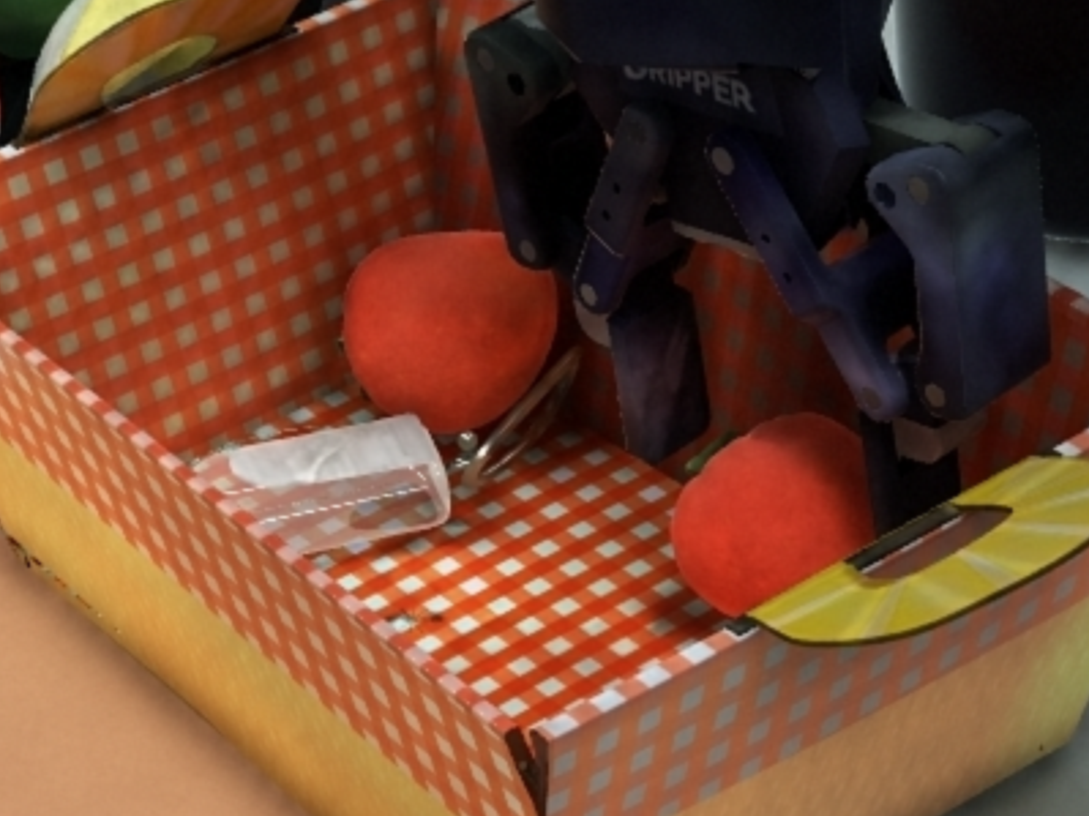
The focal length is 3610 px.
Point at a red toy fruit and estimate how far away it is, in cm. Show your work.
Pixel: (484, 317)
Endpoints: (341, 332), (554, 332)
Apparent size = 554 - 341 = 213 px
Actual size ≈ 5.2 cm
Depth = focal length × actual size / apparent size = 3610 × 5.2 / 213 = 88.1 cm
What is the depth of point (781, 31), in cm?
70.9
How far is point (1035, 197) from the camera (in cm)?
71.1
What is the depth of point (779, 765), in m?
0.71
